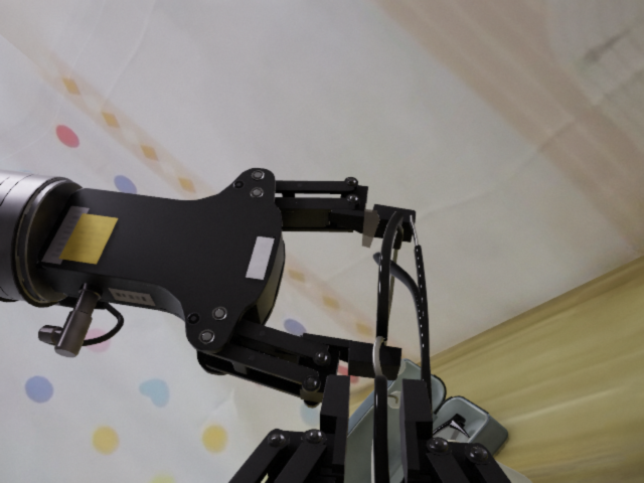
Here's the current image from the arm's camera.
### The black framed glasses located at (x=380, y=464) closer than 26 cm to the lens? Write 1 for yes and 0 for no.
1

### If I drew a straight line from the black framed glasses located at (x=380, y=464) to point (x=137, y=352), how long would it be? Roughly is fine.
58 cm

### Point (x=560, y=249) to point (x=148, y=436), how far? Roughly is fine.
53 cm

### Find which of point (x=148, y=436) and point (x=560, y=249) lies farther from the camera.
point (x=148, y=436)

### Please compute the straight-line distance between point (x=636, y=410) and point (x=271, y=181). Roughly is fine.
26 cm

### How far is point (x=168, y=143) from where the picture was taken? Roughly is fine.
60 cm

